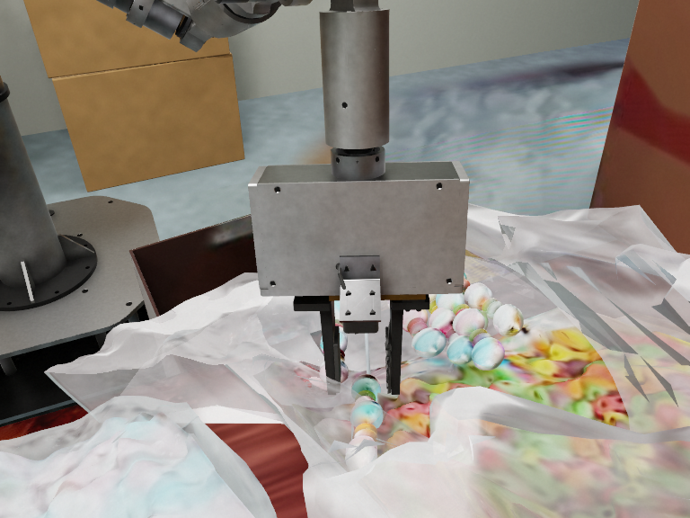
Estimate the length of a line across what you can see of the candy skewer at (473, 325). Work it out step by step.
Actual size ~ 2.6 cm
Edges: (460, 335), (484, 319)
Size in pixels = sqrt((484 - 460)**2 + (335 - 319)**2) = 29 px
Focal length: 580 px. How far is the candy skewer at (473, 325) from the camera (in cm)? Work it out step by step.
Distance = focal length * actual size / size in pixels = 580 * 2.6 / 29 = 52.0 cm
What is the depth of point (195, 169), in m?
2.252
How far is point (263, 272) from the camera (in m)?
0.400
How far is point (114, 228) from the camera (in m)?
1.359
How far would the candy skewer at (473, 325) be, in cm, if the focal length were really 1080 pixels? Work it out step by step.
Distance = focal length * actual size / size in pixels = 1080 * 2.6 / 29 = 96.8 cm
